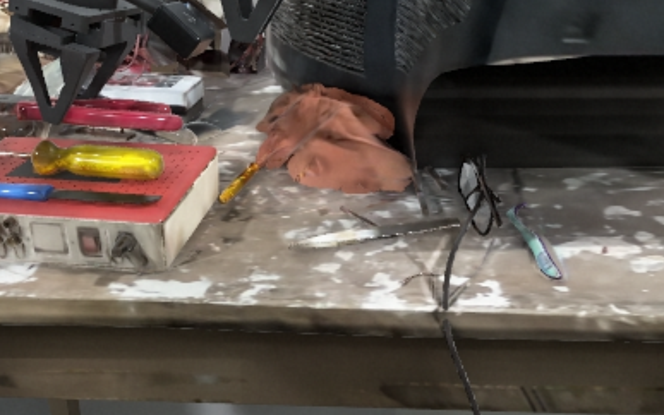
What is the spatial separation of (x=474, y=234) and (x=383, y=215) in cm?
8.2

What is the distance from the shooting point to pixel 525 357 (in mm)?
578

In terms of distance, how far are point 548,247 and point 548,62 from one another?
15.2 cm

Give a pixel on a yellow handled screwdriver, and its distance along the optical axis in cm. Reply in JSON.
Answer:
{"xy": [151, 160], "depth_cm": 58.9}

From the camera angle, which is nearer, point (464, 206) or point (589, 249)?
point (589, 249)

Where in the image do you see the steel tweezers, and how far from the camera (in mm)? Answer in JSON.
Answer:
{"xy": [350, 235], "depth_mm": 600}

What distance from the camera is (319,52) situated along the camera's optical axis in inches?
30.85

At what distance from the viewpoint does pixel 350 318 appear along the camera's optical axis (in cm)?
51.9

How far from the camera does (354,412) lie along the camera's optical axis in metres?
1.48

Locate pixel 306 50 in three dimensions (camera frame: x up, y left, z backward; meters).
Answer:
(0.172, 0.028, -0.813)

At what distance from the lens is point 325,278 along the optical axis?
557mm

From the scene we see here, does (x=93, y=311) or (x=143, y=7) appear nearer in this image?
(x=93, y=311)

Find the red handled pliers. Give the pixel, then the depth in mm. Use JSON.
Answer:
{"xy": [76, 115], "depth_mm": 616}

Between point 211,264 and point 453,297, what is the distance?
185 mm

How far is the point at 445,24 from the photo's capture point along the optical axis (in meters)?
0.58

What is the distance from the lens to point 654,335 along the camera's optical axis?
51.2 cm

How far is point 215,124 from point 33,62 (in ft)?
0.97

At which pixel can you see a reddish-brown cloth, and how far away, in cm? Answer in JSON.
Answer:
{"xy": [330, 136], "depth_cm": 72.4}

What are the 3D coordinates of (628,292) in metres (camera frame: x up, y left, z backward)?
(-0.062, -0.215, -0.537)

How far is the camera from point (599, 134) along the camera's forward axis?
2.298 feet

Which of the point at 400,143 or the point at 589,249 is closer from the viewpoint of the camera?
the point at 589,249
